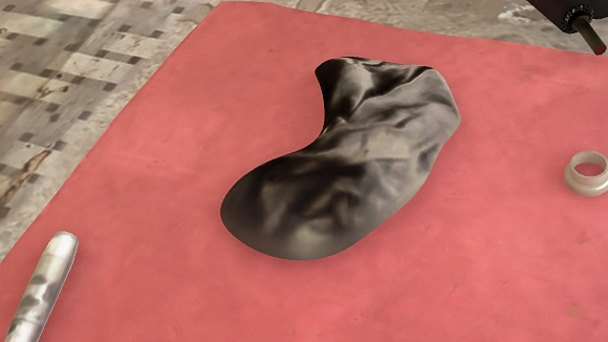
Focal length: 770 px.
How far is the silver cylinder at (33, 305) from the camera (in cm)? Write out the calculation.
Real span ≈ 2.5 cm
Opposite edges: (21, 300), (50, 313)
Span in the image = √((50 − 21)² + (313 − 300)²) = 32 px
Depth = focal length × real span ÷ span in the image = 770 × 2.5 ÷ 32 = 60.2 cm
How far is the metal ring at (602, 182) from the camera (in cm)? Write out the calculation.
Real span ≈ 3.8 cm
Opposite edges: (588, 151), (588, 196)
Span in the image = 196 − 151 = 45 px
Depth = focal length × real span ÷ span in the image = 770 × 3.8 ÷ 45 = 65.0 cm
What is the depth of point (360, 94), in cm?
67.9
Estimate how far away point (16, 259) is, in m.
0.68
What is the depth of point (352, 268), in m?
0.62
